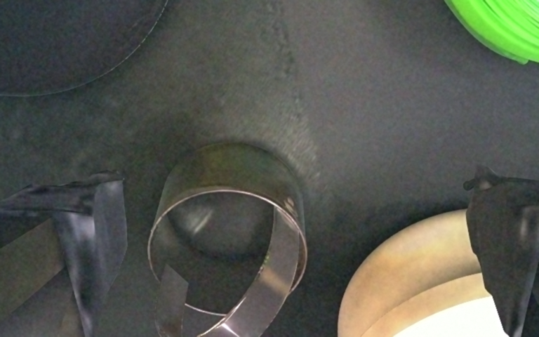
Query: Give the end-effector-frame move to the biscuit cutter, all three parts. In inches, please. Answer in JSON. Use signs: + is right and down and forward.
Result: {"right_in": -0.2, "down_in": 2.1, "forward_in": 1.5}
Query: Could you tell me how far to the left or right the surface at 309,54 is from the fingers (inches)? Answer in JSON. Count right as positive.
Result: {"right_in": 0.3}
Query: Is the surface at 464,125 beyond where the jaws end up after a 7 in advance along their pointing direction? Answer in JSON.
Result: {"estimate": false}
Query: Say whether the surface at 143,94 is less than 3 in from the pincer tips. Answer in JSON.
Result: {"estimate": false}
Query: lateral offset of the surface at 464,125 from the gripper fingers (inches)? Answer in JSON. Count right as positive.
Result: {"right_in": 2.5}
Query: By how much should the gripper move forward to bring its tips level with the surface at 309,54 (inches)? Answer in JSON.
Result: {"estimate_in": 3.9}
